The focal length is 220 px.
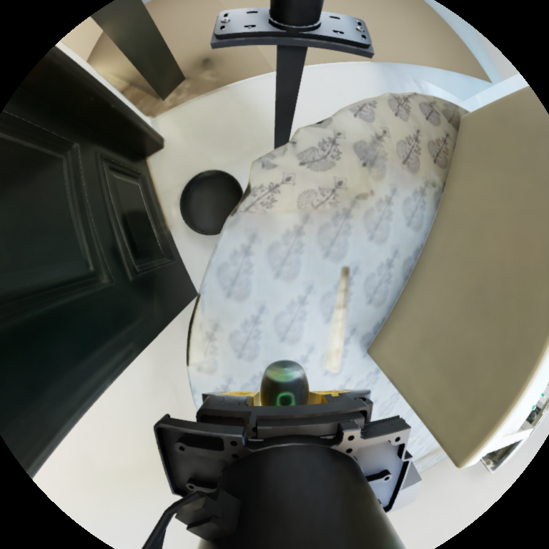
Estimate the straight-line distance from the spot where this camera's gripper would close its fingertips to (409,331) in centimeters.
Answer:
12.9

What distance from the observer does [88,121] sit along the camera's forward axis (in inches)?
14.33

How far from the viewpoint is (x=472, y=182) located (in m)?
0.145

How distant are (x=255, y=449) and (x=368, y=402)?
56 millimetres

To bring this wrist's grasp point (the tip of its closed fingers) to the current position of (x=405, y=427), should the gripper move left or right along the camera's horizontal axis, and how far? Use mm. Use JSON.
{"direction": "right", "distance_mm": 43}

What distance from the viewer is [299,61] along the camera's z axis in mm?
215

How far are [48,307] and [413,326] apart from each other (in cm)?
47.7

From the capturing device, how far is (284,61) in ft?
0.706

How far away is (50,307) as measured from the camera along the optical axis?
0.208 m

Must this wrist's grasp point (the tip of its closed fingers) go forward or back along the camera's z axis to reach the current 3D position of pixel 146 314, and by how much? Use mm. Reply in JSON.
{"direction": "forward", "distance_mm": 333}

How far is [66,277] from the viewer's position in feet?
0.902

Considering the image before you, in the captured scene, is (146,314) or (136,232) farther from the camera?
(136,232)

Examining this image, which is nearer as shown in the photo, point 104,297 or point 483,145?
point 483,145

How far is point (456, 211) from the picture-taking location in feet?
0.536

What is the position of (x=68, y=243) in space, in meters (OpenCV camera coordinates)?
(-0.404, -0.061, 0.293)

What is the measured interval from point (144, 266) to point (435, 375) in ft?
2.250

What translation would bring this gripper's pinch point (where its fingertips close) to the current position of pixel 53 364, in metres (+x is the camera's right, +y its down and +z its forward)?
(-0.317, 0.028, 0.025)

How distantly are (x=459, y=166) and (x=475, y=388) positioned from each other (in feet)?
0.774

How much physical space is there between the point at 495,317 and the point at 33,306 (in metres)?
0.500

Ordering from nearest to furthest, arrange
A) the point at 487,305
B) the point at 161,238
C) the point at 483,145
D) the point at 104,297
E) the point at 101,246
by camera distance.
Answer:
the point at 487,305 → the point at 483,145 → the point at 104,297 → the point at 101,246 → the point at 161,238

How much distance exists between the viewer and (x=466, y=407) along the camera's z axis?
82mm

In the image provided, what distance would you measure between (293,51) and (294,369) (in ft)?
1.234

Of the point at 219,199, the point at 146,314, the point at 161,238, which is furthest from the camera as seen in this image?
the point at 219,199

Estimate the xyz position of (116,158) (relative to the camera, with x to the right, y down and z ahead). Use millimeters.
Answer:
(-547, -403, 545)

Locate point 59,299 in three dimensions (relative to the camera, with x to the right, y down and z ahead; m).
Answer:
(-0.347, 0.041, 0.231)

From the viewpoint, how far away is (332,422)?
0.065m

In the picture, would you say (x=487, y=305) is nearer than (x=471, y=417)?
No
